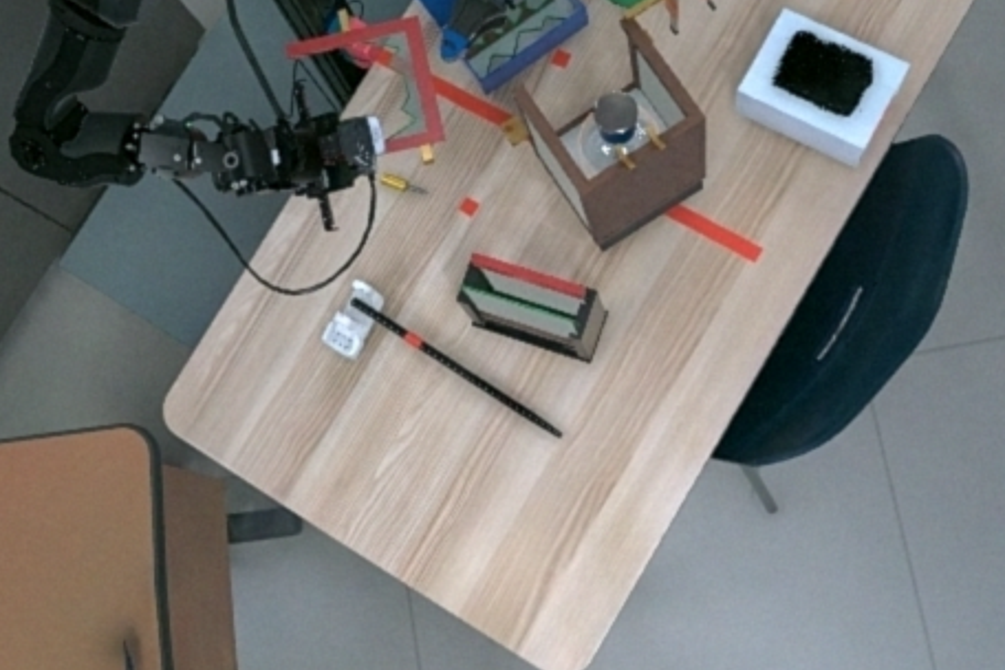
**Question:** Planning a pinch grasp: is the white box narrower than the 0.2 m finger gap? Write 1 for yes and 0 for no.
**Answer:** 1

